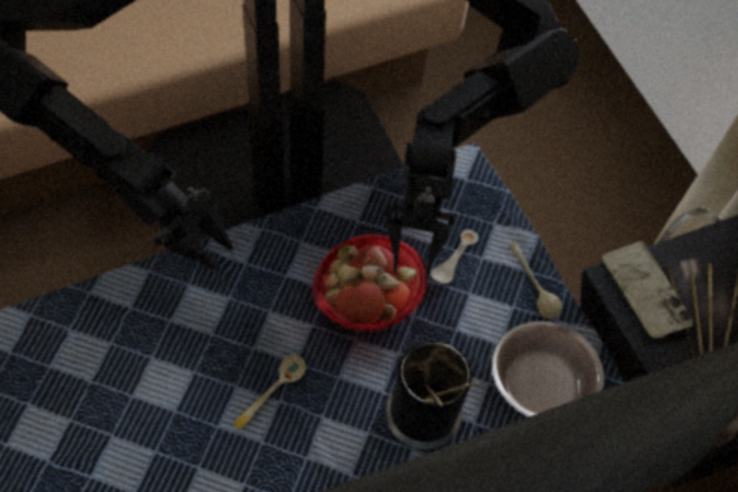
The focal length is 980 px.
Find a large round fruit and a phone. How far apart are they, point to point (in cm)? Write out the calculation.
Large round fruit: at (352, 296), depth ≈ 159.0 cm
Phone: at (660, 302), depth ≈ 158.6 cm
Gap in the image plane ≈ 49.6 cm
Depth gap = 159.0 − 158.6 = 0.4 cm
Total distance = √(gap in the image plane² + depth gap²) = √(49.6² + 0.4²) = 49.6 cm
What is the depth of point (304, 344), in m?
1.663
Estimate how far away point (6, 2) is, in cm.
147.9
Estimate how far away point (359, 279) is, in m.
1.628
